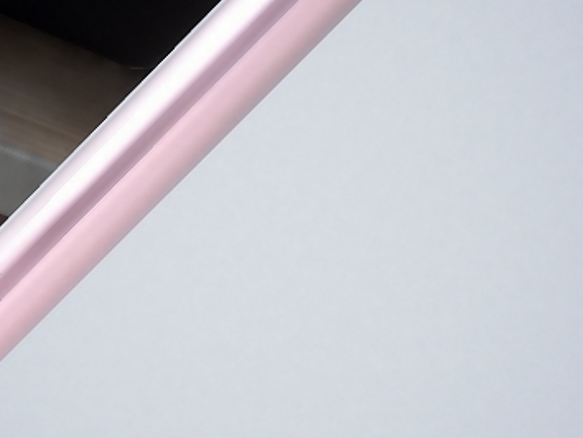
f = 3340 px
**Question:** I'd like the distance from the camera to the surface at <476, 285>. Answer in inches. A rough figure will do.
**Answer:** 15 in

**Question:** How much distance lies between the surface at <40, 252> and the surface at <506, 15>, point to point, in inches? A rough figure will do.
**Answer:** 3 in

**Question:** Please report the distance between the lens and the surface at <27, 205>. Answer in inches. A rough figure will do.
**Answer:** 16 in

**Question:** What is the Euclidean distance between the surface at <27, 205> and the surface at <476, 285>, in inches? A rough figure will do.
**Answer:** 2 in

**Question:** What's the camera's distance to the surface at <40, 252>, in inches? A rough figure will do.
**Answer:** 16 in

**Question:** distance from the surface at <112, 216> to the surface at <328, 186>, in inches? A rough figure will do.
**Answer:** 1 in

